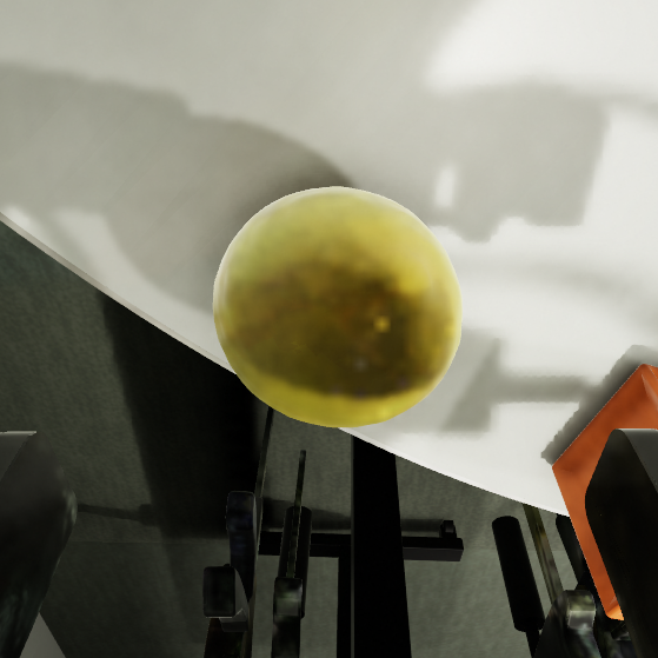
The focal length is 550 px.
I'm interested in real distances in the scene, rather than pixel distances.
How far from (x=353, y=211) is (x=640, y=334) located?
0.11 metres

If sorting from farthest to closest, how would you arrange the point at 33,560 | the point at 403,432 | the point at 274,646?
the point at 274,646, the point at 403,432, the point at 33,560

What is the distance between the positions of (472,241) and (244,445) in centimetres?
121.7

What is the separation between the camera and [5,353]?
1146 mm

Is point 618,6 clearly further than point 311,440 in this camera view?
No

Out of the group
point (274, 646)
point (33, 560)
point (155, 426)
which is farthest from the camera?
point (155, 426)

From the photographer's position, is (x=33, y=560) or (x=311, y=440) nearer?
(x=33, y=560)

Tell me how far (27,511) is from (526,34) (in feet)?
0.42

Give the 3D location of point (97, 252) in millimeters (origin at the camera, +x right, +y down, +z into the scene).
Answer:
(-63, -21, 150)

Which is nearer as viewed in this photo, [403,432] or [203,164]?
[203,164]

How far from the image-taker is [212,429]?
1270 millimetres

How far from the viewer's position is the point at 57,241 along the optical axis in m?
0.15

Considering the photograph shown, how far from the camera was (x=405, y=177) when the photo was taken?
13.5cm

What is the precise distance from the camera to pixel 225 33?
0.12 metres

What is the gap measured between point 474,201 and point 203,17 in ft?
0.25

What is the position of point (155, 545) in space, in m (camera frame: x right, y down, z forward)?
(-0.481, 0.602, 1.560)

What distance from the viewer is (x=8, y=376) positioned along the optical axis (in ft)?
3.88

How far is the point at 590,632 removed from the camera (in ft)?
1.11

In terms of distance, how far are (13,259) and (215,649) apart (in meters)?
0.91

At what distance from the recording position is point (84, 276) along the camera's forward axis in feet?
0.51

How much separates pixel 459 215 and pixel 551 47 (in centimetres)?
4.3

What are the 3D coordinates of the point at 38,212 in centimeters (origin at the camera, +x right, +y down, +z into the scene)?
(-7.5, -3.0, 14.4)

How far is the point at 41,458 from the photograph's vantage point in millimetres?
84
